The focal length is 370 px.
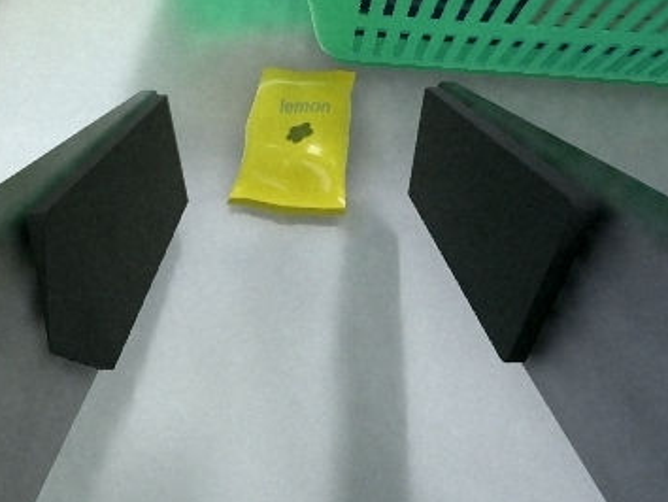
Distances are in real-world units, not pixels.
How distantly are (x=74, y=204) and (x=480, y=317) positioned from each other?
0.208 ft

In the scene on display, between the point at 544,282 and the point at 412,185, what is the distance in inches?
1.99

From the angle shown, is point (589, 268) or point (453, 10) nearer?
point (589, 268)

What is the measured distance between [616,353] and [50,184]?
6.7 cm

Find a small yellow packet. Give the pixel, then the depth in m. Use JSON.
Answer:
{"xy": [312, 170], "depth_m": 0.110}

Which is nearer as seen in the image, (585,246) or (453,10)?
(585,246)

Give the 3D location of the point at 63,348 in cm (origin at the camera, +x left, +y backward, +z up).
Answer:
(3.4, -4.4, -1.1)

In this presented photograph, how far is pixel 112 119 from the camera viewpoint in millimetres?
59

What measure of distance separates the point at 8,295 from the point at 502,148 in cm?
6.5

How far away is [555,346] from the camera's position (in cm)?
5.4

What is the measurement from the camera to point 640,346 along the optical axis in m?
0.042

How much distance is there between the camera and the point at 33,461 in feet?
0.135

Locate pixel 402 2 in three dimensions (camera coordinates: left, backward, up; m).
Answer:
(-0.020, -0.107, 0.078)

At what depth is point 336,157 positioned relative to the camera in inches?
4.42

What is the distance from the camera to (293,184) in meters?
0.112

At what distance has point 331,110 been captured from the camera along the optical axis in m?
0.116

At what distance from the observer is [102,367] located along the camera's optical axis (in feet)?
0.172

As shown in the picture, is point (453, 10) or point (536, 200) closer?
point (536, 200)
